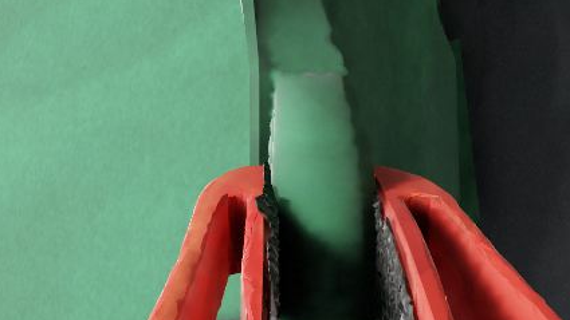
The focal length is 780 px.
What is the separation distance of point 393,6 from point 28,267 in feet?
0.914

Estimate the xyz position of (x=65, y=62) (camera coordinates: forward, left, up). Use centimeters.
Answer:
(39.5, 11.2, 5.0)

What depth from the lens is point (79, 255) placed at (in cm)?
35.3

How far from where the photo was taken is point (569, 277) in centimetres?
22.3

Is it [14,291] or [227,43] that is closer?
[227,43]

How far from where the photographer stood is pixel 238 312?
0.948 ft

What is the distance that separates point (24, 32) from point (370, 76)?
0.332 meters

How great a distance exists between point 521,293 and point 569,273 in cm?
16.4

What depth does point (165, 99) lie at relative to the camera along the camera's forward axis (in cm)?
34.0

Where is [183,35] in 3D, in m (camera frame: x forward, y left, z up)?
(0.342, 0.045, 0.055)

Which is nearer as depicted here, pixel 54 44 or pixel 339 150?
pixel 339 150

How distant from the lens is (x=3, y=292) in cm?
38.4

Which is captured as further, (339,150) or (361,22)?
(361,22)

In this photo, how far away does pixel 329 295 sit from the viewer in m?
0.089

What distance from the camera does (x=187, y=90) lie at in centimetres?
33.3

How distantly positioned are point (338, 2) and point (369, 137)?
0.028 m

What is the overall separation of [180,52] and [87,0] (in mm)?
83

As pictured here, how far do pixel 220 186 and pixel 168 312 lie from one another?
0.029 meters

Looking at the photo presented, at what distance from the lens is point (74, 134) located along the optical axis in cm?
37.6

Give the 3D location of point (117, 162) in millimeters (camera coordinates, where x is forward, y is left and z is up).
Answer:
(351, 76, -1)

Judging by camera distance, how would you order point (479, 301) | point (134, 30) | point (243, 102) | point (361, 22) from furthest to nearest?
point (134, 30) → point (243, 102) → point (361, 22) → point (479, 301)

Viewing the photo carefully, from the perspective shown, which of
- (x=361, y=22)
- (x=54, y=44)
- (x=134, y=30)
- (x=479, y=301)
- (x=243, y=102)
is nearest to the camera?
(x=479, y=301)

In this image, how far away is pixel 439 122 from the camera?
201 millimetres
